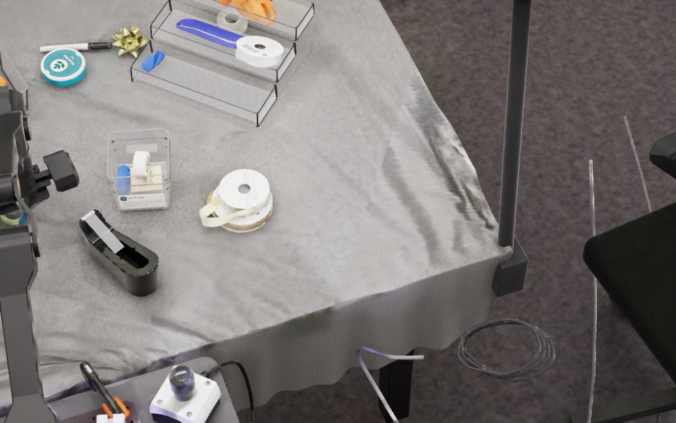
**Question:** If I'm looking through this camera, how far away is the tape roll seen at x=139, y=156?
**Answer:** 2.39m

**Question:** the depth at the clear containers seen at x=239, y=94?
**Answer:** 2.58m

**Question:** How far does the black tape dispenser seen at x=133, y=268 lie from the point of view of this shot?
**Answer:** 2.29m

**Question:** dist the tape roll seen at x=139, y=156 to the black tape dispenser seen at x=133, y=268?
**Answer:** 0.20m

**Question:** Along the viewing direction, how far away is the white ribbon spool seen at x=231, y=190?
**Answer:** 2.41m

